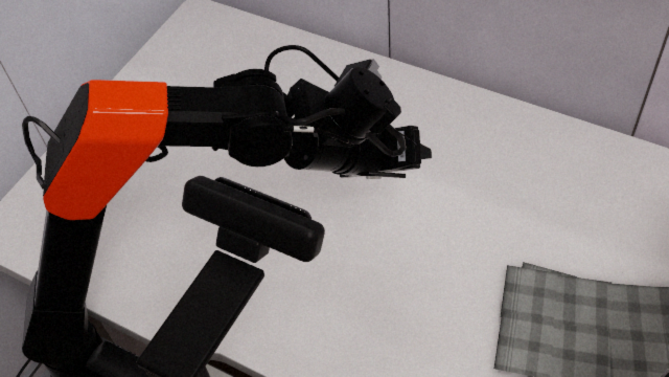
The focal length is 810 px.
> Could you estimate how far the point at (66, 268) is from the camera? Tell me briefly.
Approximately 92.9cm.
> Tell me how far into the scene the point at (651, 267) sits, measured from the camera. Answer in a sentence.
That's 108.7cm.
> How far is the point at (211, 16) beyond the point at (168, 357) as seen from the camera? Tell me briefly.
Close to 80.7cm.
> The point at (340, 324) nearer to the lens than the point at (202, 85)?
yes
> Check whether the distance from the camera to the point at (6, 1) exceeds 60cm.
yes
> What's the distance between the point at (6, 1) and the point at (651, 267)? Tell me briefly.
approx 94.3cm
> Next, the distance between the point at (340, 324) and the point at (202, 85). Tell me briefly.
Estimated: 50.0cm.
